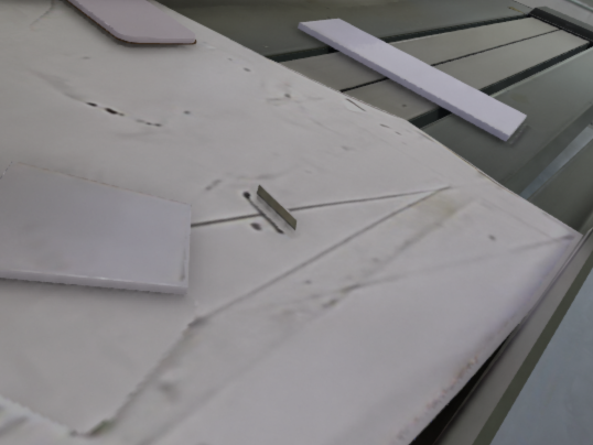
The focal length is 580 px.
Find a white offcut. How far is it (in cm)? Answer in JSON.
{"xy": [335, 31], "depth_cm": 38.0}
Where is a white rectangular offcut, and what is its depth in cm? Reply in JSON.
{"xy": [47, 239], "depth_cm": 13.7}
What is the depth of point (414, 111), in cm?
31.4
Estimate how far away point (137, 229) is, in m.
0.150
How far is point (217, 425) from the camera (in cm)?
11.5
